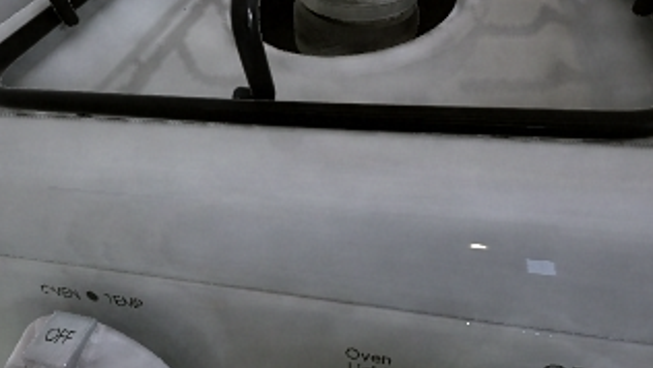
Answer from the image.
How much depth separates the spot at [550, 234] from the spot at [311, 21]? 11.1 cm
What is the distance between the camera and the spot at [265, 263]? 9.5 cm
Q: distance between the spot at [341, 164] and the spot at [48, 203]? 8.0 cm
distance from the spot at [311, 21] to the spot at [550, 234]? 14.9 cm
What's the distance to the spot at [48, 203] from the camera position? 10.8 cm
Range to the spot at [341, 164]? 8.9 cm
Determine whether the spot at [311, 149] is positioned at a distance of less than 20 cm from the camera. Yes
Tell me the distance from the camera to the spot at [511, 352]. 8.7 cm
